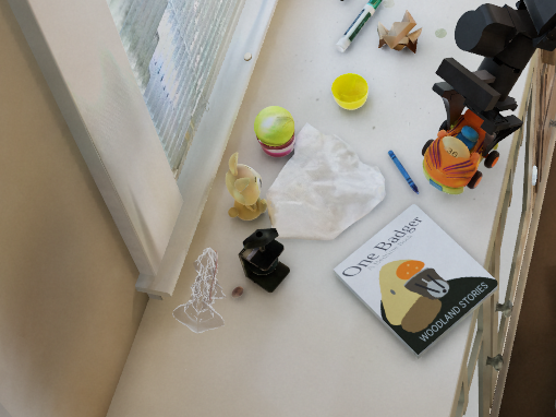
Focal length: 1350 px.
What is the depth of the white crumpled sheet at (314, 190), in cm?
203.9
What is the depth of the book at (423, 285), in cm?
205.8
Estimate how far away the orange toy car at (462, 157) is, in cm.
198.0
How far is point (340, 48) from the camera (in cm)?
218.9
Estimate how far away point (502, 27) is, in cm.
183.2
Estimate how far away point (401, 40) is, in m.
2.17
